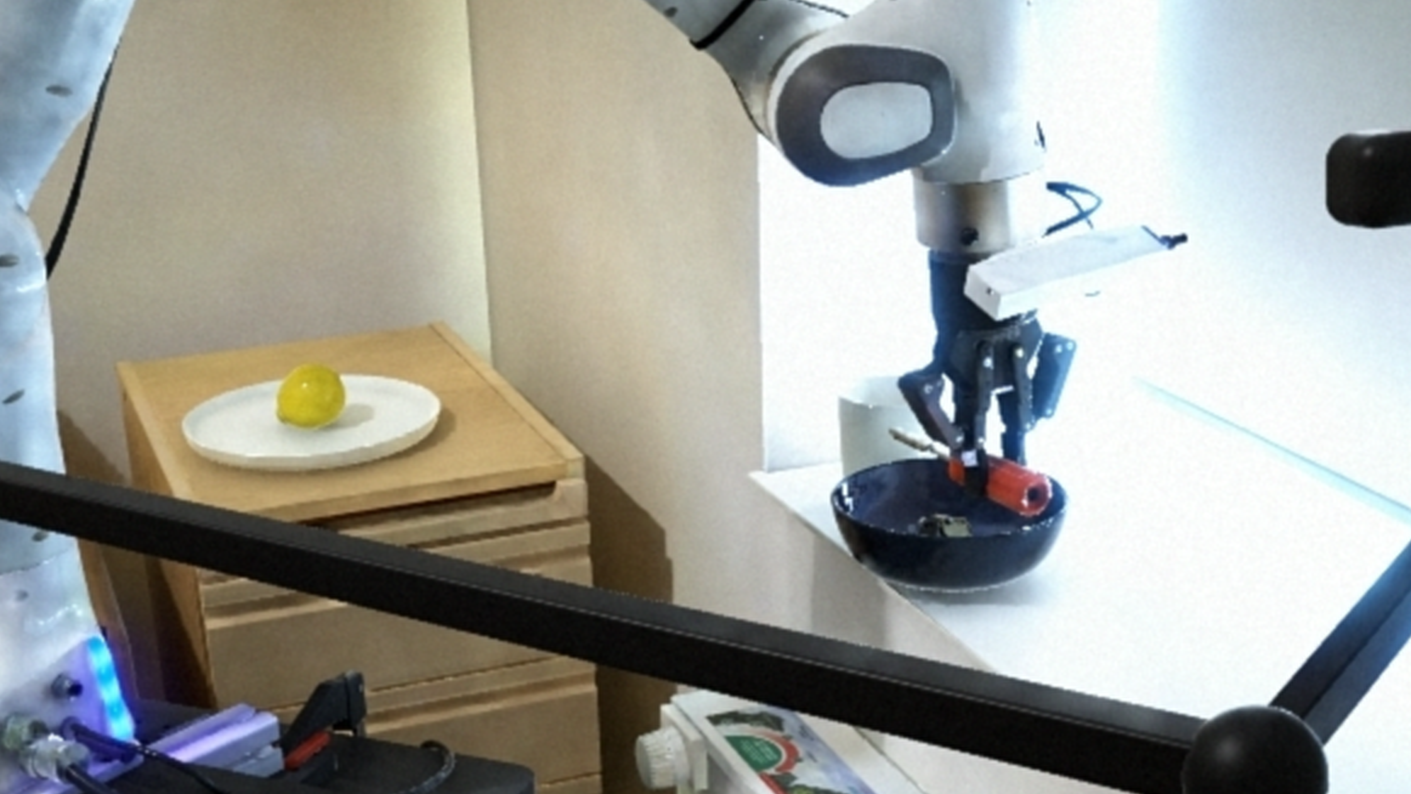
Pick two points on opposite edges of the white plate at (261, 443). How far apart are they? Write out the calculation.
Physical size: about 26.2 cm
Opposite edges: (184, 434), (439, 412)
Size in pixels = sqrt((439 - 184)^2 + (434 - 412)^2) = 256 px
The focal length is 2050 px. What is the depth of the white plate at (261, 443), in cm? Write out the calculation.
Depth = focal length * physical size / size in pixels = 2050 * 26.2 / 256 = 209.8 cm
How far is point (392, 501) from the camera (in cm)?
199.1
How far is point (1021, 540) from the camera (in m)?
1.534
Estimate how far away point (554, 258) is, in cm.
237.9
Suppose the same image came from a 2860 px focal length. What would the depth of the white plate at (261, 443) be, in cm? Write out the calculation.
Depth = focal length * physical size / size in pixels = 2860 * 26.2 / 256 = 292.7 cm
